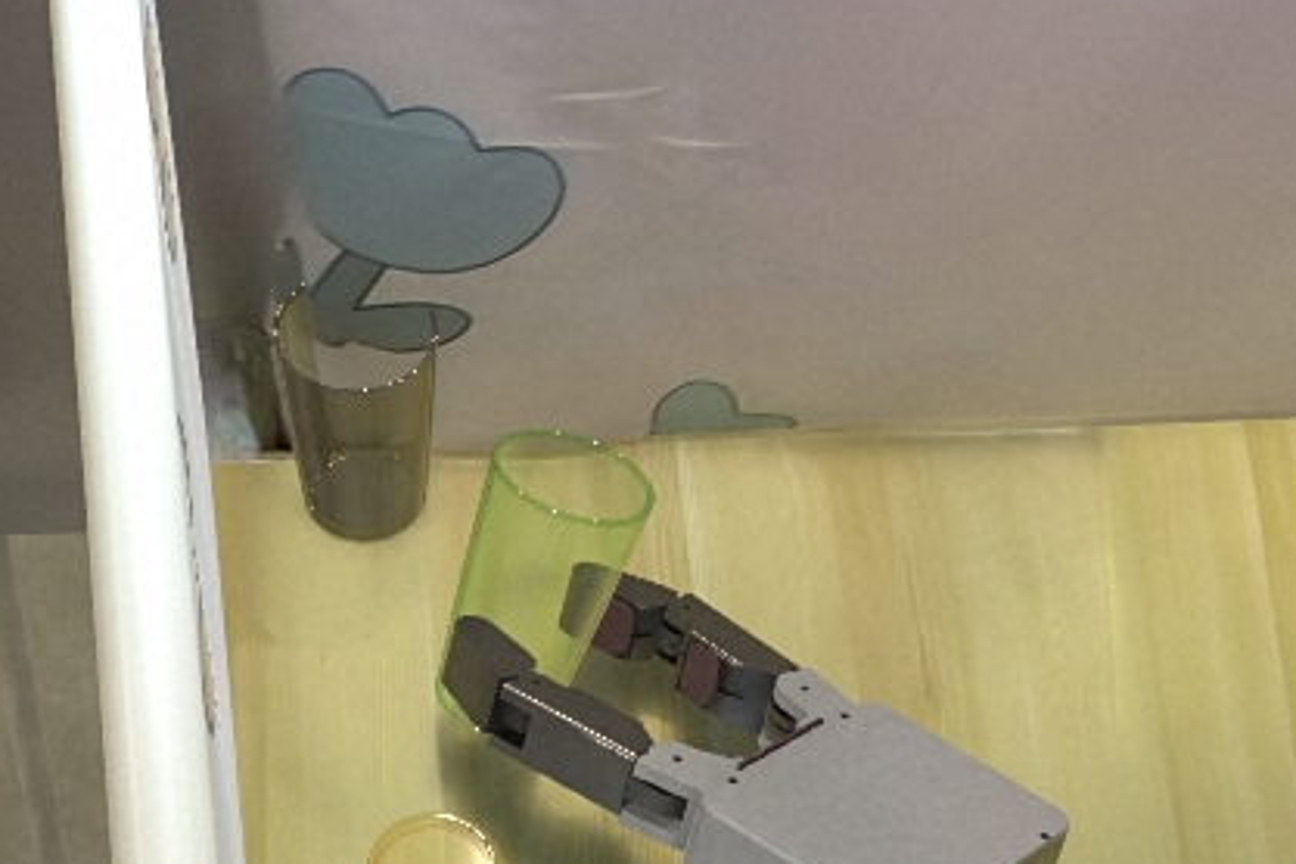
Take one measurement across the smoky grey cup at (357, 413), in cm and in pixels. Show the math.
Real size ≈ 7.5 cm
Edges: (286, 413), (435, 413)
Apparent size = 435 - 286 = 149 px
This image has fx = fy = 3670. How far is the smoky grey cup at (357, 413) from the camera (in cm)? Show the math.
Distance = focal length · real size / apparent size = 3670 · 7.5 / 149 = 184.7 cm
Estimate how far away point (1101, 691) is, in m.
1.928
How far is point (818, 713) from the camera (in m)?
1.784
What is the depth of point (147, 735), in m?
0.648
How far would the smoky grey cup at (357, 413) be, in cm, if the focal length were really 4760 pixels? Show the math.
Distance = focal length · real size / apparent size = 4760 · 7.5 / 149 = 239.6 cm
